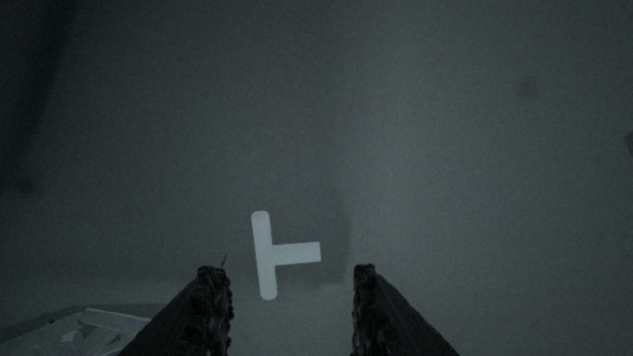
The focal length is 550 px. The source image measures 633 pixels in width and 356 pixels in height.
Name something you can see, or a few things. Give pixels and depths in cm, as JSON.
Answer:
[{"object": "white t-shape", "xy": [266, 262], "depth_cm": 10.2}]

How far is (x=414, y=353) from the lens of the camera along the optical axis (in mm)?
65

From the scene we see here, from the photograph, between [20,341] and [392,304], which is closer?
[392,304]

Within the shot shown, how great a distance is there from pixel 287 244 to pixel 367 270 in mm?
22

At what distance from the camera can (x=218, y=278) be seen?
0.286 ft

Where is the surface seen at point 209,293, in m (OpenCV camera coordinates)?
(-0.016, 0.017, 0.080)

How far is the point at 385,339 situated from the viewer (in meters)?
0.07

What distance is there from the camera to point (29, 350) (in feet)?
0.36

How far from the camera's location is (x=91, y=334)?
0.11m

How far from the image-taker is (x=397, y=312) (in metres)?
0.08

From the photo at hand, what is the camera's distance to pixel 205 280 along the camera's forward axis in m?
0.08

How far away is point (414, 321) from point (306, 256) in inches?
1.29

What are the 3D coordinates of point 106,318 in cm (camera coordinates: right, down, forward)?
(-4.1, 2.8, 10.8)

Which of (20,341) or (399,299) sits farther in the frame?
(20,341)

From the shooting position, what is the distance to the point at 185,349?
0.07 meters

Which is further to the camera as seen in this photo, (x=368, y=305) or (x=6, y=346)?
(x=6, y=346)
